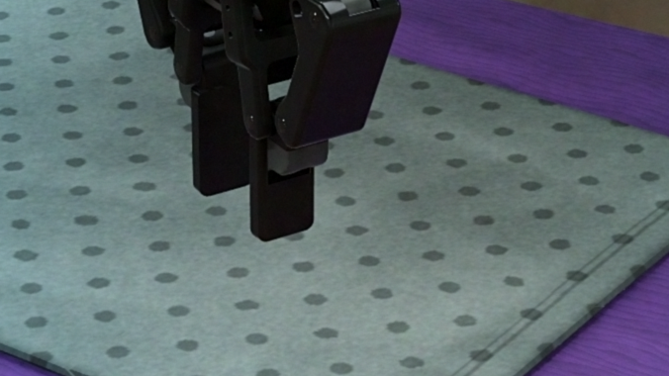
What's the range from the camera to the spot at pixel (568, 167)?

~112.1 cm.

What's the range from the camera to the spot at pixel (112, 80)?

~119.4 cm.

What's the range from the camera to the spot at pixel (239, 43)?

~86.1 cm.

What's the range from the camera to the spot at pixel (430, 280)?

~103.7 cm.

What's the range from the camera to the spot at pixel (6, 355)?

~99.6 cm.

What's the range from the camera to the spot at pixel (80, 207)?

~108.9 cm.

